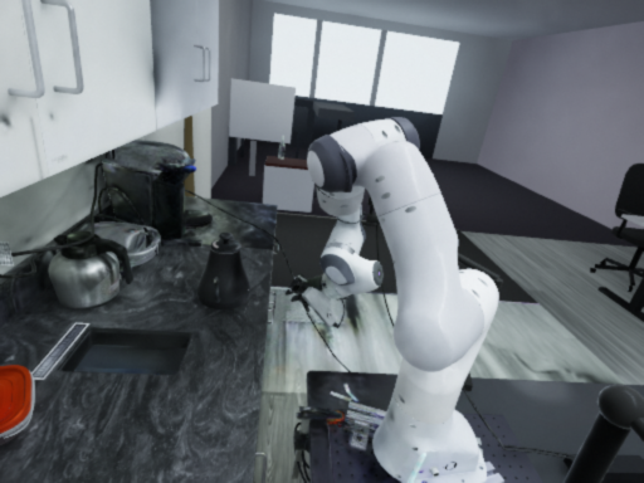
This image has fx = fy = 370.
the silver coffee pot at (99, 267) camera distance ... 935 mm.
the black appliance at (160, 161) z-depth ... 1284 mm.
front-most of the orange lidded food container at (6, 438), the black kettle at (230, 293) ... The orange lidded food container.
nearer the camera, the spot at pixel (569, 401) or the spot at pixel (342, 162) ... The spot at pixel (342, 162).
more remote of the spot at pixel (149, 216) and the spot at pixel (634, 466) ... The spot at pixel (149, 216).
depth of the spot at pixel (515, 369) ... 2287 mm.
